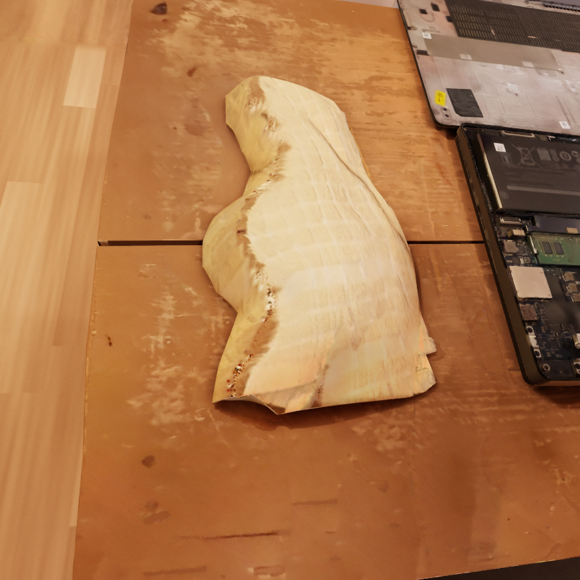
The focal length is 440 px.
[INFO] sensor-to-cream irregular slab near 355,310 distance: 29 cm.
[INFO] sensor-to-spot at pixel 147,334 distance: 29 cm.
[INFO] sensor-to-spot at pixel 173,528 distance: 24 cm.
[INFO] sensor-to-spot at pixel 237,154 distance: 38 cm.
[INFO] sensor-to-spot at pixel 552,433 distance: 31 cm.
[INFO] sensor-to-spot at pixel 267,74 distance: 43 cm.
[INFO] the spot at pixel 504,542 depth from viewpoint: 27 cm.
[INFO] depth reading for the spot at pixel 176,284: 31 cm.
